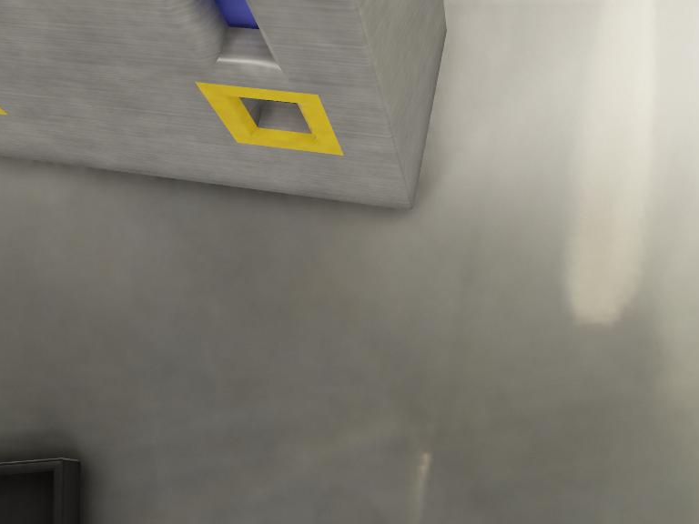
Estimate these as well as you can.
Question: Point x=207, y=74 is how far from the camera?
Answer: 21.4 cm

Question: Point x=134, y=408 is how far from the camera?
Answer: 28.3 cm

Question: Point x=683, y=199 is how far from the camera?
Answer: 27.4 cm

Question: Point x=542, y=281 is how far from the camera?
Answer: 27.3 cm

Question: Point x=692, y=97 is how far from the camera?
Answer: 28.2 cm

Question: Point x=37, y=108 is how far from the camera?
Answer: 26.1 cm

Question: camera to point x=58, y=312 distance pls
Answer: 29.7 cm

